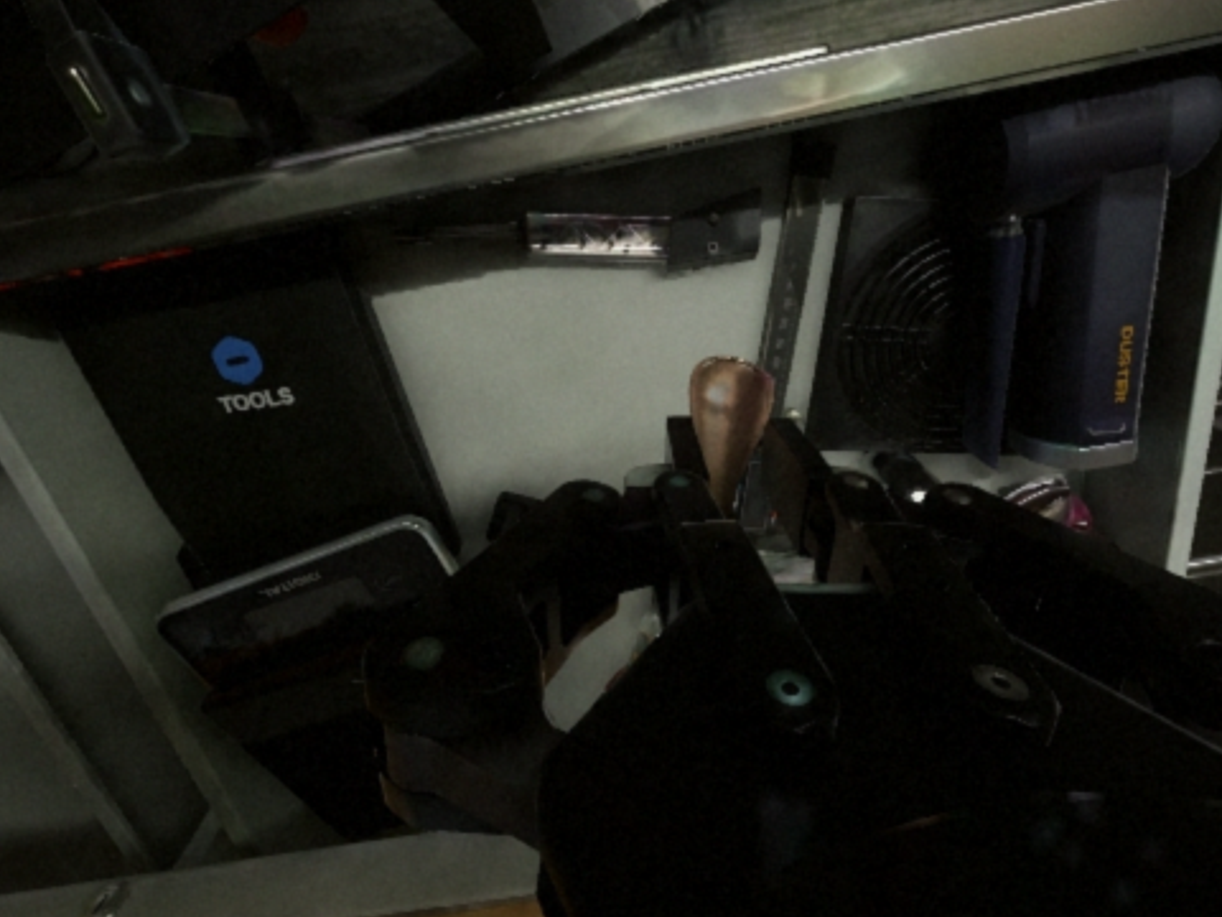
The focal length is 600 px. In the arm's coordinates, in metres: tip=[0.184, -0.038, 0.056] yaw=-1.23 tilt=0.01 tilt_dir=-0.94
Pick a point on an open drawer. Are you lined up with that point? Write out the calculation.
Open drawer: pixel (622, 355)
Going straight down, the gripper lands at: (673, 332)
Gap right in the picture ≈ -0.025 m
Gap up in the picture ≈ -0.011 m
Picture right, in the arm's axes = (cos(yaw), sin(yaw)) = (cos(-1.23), sin(-1.23)) = (0.334, -0.942)
Picture up, in the arm's axes = (-sin(yaw), cos(yaw)) = (0.942, 0.334)
Move = gap right * picture right + gap up * picture up = -0.025 * (0.334, -0.942) + (-0.011) * (0.942, 0.334) = (-0.019, 0.020) m
Goal = tip + move = (0.184, -0.038) + (-0.019, 0.020) = (0.165, -0.018) m
Distance to move = sqrt((-0.019)^2 + 0.020^2) = 0.028 m
Lined up (within 0.02 m)? 0.028 >= 0.02, so no
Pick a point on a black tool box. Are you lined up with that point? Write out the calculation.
Black tool box: pixel (227, 375)
Going straight down, the gripper lands at: (673, 332)
Gap right in the picture ≈ -0.204 m
Gap up in the picture ≈ -0.012 m
Picture right, in the arm's axes = (cos(yaw), sin(yaw)) = (cos(-1.23), sin(-1.23)) = (0.334, -0.942)
Picture up, in the arm's axes = (-sin(yaw), cos(yaw)) = (0.942, 0.334)
Move = gap right * picture right + gap up * picture up = -0.204 * (0.334, -0.942) + (-0.012) * (0.942, 0.334) = (-0.079, 0.188) m
Goal = tip + move = (0.184, -0.038) + (-0.079, 0.188) = (0.105, 0.150) m
Distance to move = sqrt((-0.079)^2 + 0.188^2) = 0.204 m
Lined up (within 0.02 m)? 0.204 >= 0.02, so no
